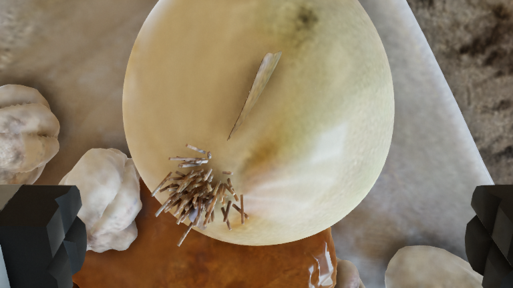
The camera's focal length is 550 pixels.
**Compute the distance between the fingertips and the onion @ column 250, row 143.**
Roughly 28 millimetres

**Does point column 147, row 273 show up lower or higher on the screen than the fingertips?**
Lower

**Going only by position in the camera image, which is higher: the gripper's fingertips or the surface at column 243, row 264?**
The gripper's fingertips

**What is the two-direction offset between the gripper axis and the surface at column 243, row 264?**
Left 9 millimetres / down 68 millimetres

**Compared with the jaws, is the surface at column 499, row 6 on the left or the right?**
Right

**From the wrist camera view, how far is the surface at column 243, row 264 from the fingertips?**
Roughly 99 millimetres

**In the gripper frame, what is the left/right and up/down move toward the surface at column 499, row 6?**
Right 91 millimetres / up 18 millimetres

